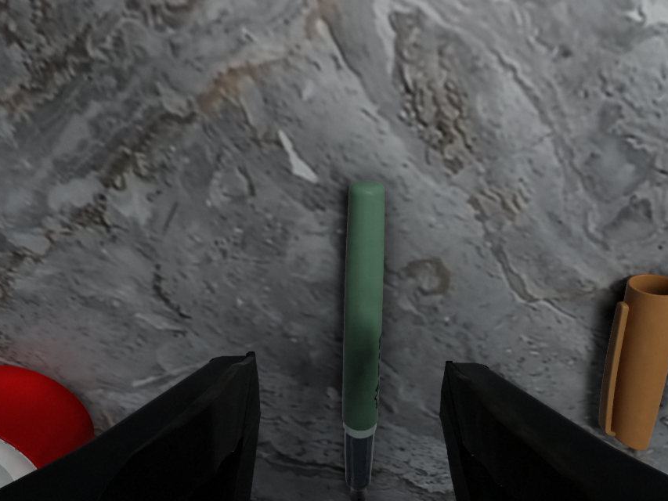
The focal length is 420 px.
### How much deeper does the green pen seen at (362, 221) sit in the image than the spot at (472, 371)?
3.5 cm

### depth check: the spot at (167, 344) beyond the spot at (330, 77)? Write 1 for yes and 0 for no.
1

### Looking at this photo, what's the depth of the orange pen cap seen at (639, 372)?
11.8 cm

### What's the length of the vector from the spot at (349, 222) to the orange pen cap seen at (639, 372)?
9.4 cm

